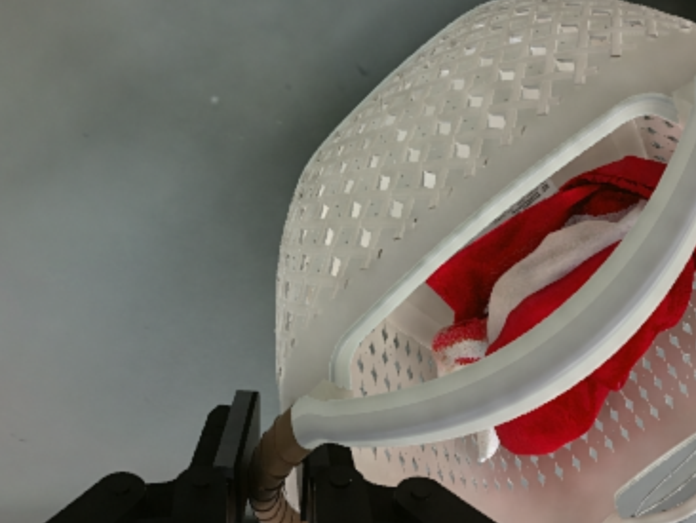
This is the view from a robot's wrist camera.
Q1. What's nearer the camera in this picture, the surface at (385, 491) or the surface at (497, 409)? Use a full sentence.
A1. Weighing the surface at (385, 491) against the surface at (497, 409) for camera distance, the nearer is the surface at (497, 409).

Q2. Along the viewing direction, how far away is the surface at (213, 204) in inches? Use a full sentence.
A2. The surface at (213, 204) lies at roughly 10.8 inches from the camera.

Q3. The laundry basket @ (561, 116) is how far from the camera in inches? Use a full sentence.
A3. The laundry basket @ (561, 116) has a depth from the camera of 4.3 inches.

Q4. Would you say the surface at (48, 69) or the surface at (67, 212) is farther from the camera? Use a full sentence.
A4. From the camera's viewpoint, the farther of the surface at (48, 69) and the surface at (67, 212) is the surface at (67, 212).

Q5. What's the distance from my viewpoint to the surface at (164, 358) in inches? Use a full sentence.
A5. The surface at (164, 358) sits 13.6 inches from the camera.

